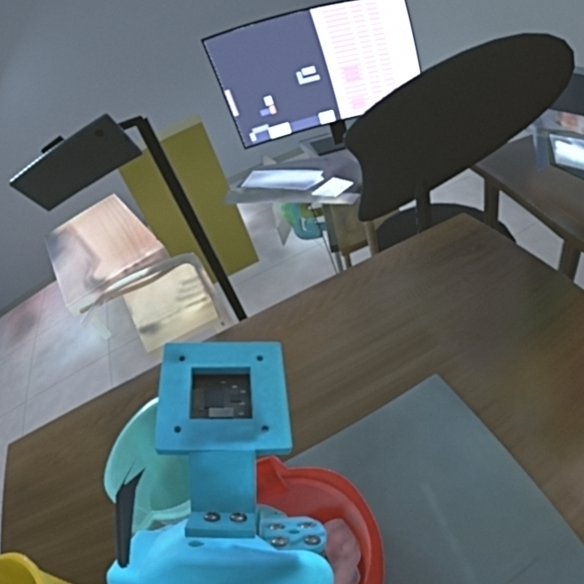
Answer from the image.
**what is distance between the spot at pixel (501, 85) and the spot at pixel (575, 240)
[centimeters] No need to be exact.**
30

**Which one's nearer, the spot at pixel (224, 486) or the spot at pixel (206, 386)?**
spot at pixel (224, 486)

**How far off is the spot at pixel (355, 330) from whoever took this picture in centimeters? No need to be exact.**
49

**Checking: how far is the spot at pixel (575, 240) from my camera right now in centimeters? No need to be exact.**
57

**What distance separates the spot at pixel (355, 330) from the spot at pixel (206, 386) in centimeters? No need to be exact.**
37

